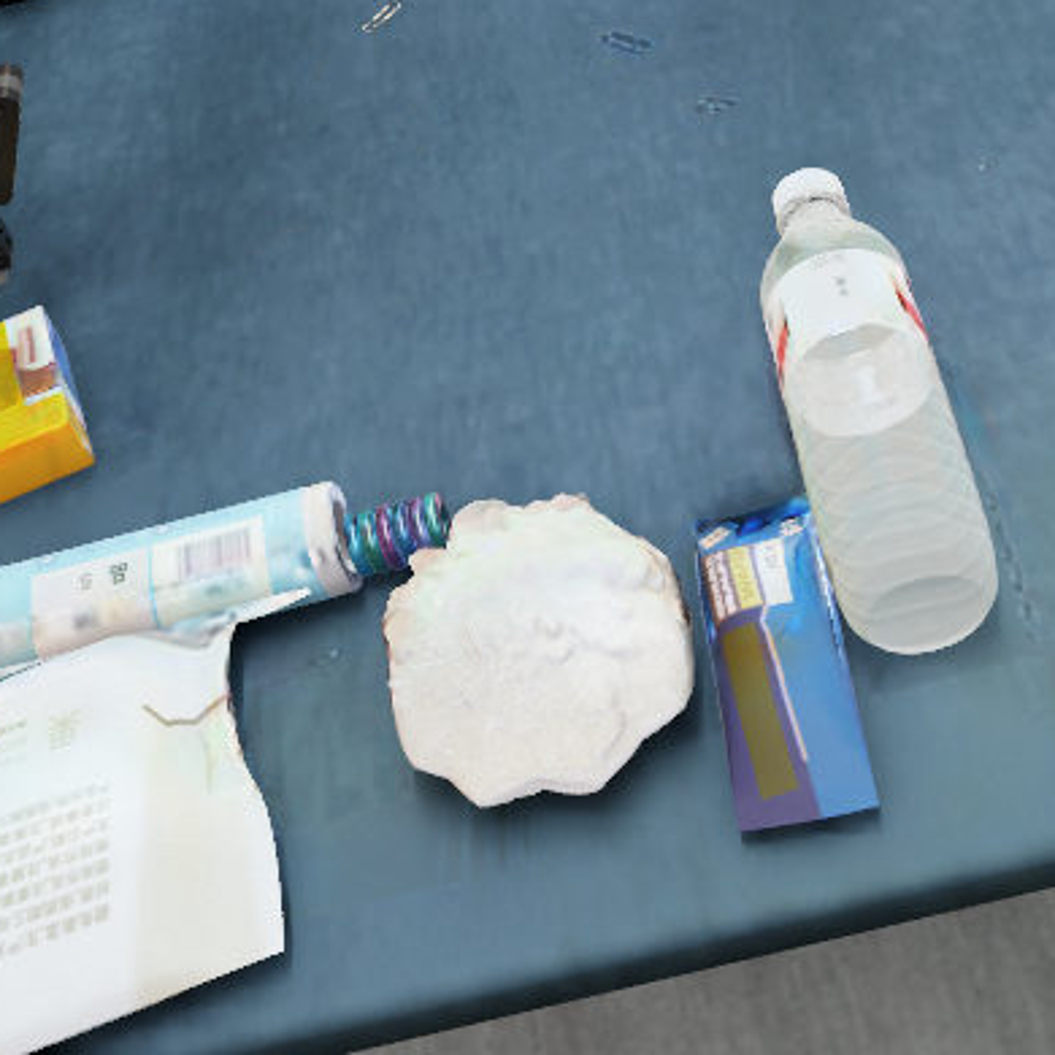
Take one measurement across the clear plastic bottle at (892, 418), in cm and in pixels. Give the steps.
Physical size ≈ 6.1 cm
Edge pixels: (795, 443), (949, 405)
Size in the image = sqrt((949 - 795)^2 + (443 - 405)^2) = 159 px
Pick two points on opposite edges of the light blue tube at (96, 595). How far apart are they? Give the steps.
Physical size ≈ 3.9 cm
Edge pixels: (84, 546), (108, 638)
Size in the image = sqrt((108 - 84)^2 + (638 - 546)^2) = 95 px
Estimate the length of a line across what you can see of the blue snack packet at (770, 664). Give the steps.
Physical size ≈ 5.0 cm
Edge pixels: (714, 677), (844, 649)
Size in the image = sqrt((844 - 714)^2 + (677 - 649)^2) = 133 px
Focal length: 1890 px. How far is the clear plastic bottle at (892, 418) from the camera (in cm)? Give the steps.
Distance from the camera = focal length * physical size / size in the image = 1890 * 6.1 / 159 = 72.5 cm
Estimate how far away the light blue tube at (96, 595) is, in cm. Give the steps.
Distance from the camera = focal length * physical size / size in the image = 1890 * 3.9 / 95 = 77.6 cm
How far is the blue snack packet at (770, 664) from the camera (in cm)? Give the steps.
Distance from the camera = focal length * physical size / size in the image = 1890 * 5.0 / 133 = 71.1 cm
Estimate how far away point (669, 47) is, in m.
0.99
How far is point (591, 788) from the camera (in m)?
0.67
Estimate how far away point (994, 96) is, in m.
0.92
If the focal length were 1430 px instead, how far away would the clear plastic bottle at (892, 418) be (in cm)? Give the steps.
Distance from the camera = focal length * physical size / size in the image = 1430 * 6.1 / 159 = 54.9 cm
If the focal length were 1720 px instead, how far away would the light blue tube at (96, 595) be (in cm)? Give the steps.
Distance from the camera = focal length * physical size / size in the image = 1720 * 3.9 / 95 = 70.6 cm
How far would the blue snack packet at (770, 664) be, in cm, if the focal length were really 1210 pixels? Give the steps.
Distance from the camera = focal length * physical size / size in the image = 1210 * 5.0 / 133 = 45.5 cm
